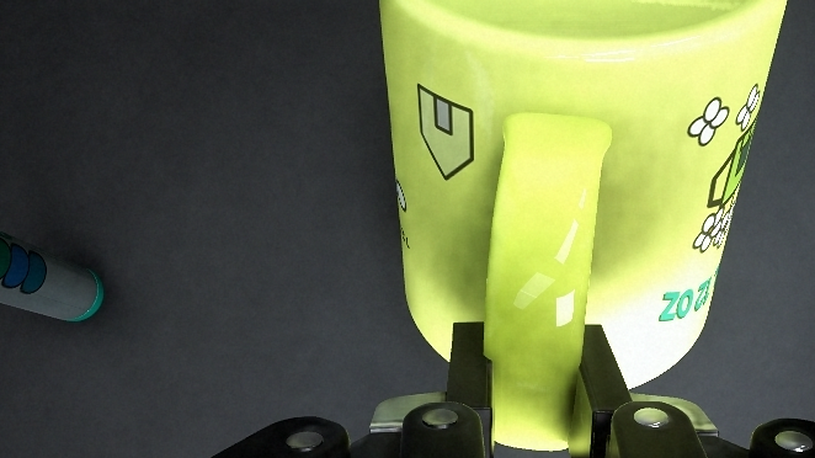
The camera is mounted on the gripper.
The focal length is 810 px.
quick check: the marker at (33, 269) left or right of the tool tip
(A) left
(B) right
A
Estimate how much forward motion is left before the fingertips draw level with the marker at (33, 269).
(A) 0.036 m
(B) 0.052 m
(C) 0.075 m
B
